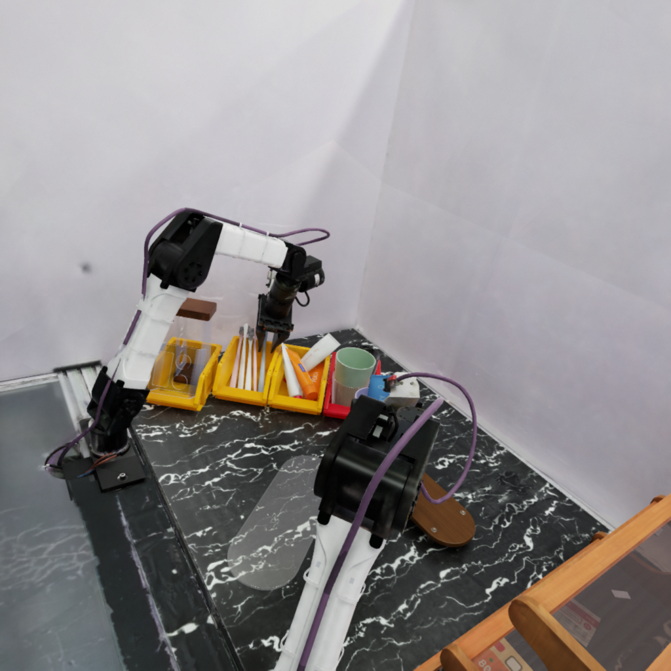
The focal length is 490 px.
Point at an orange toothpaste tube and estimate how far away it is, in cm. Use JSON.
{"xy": [304, 381], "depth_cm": 109.4}
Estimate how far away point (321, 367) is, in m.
1.192
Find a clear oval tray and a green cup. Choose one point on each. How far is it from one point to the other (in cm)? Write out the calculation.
Clear oval tray: at (274, 521), depth ≈ 82.1 cm
Green cup: at (349, 363), depth ≈ 111.0 cm
Gap in the image plane ≈ 28.3 cm
Depth gap = 111.0 - 82.1 = 28.9 cm
Distance = sqrt(gap in the image plane^2 + depth gap^2) = sqrt(28.3^2 + 28.9^2) = 40.4 cm
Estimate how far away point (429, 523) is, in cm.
83.8
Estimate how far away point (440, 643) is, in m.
0.689
